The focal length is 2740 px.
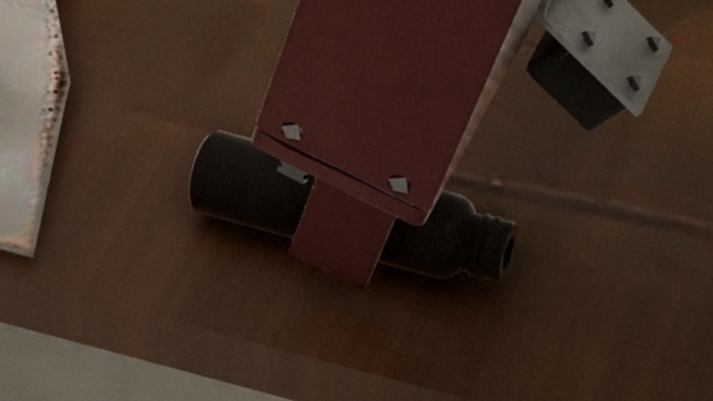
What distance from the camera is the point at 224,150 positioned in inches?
29.15

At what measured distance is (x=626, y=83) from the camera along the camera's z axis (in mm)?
662

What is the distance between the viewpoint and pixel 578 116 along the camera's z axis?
2.203 ft

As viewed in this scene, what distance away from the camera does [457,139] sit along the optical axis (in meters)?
0.59

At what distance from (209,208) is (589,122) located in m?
0.12

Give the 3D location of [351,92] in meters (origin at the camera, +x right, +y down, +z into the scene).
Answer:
(-0.001, -0.024, 0.597)

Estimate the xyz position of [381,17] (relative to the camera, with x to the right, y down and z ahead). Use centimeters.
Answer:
(0.5, -3.9, 58.0)

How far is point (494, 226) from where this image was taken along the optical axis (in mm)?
725

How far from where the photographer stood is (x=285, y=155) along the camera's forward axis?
2.025 feet

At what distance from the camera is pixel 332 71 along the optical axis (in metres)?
0.59

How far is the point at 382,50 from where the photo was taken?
1.922 feet

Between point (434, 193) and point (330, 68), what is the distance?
0.04 metres

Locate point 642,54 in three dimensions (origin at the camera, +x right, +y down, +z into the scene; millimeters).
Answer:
(70, -36, 670)

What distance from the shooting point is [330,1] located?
0.58 metres
